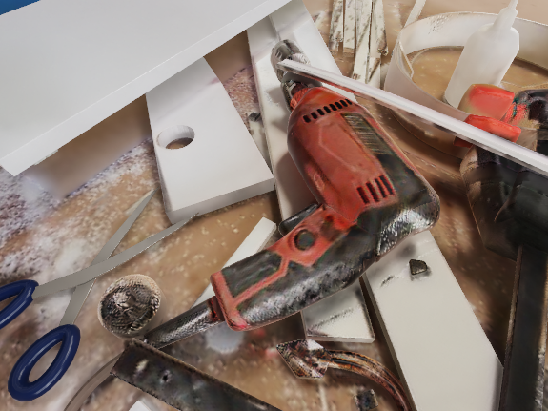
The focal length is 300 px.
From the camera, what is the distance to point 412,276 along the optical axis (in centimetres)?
21.1

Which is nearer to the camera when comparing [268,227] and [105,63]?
[268,227]

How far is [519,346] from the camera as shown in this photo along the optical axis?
6.91 inches

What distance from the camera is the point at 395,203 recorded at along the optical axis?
18.7 cm

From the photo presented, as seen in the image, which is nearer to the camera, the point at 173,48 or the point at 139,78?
the point at 139,78

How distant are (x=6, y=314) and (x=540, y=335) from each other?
1.124 feet

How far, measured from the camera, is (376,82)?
36.8 cm

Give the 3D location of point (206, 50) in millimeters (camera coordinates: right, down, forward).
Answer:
(-70, -164, 318)

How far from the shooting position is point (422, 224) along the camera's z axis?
0.645 feet

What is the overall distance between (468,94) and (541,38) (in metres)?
0.213

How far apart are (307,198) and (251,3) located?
25.6cm

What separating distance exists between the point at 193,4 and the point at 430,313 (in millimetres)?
390

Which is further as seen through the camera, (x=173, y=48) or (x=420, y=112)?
(x=173, y=48)

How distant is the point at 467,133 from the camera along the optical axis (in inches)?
8.11

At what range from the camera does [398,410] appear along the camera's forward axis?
17.8 centimetres

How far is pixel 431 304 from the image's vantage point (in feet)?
0.654

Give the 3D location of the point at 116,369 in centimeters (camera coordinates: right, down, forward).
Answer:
(-7.8, 8.1, 15.8)

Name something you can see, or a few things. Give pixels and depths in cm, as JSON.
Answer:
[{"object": "large white board", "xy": [67, 72], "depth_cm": 27.2}, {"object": "long white trim strip", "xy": [337, 80], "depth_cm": 25.3}, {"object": "white panel", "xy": [232, 155], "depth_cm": 28.6}, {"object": "black metal bar", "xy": [174, 388], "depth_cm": 15.2}]
